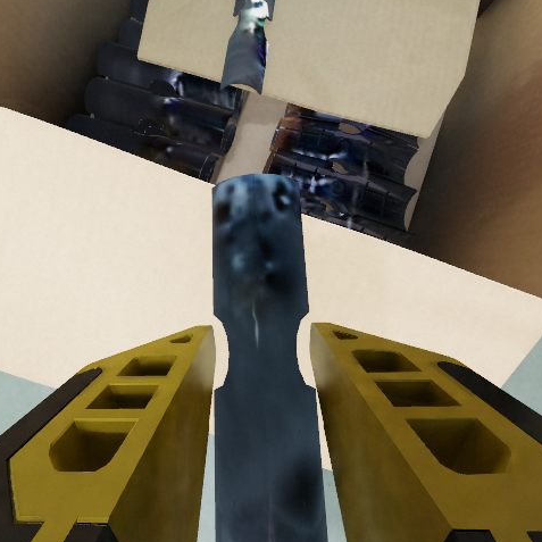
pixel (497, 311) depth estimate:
14.1 centimeters
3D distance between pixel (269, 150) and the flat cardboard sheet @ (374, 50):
11.4 centimeters
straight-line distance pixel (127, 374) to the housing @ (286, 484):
5.4 centimeters
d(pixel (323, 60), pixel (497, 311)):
21.6 centimeters
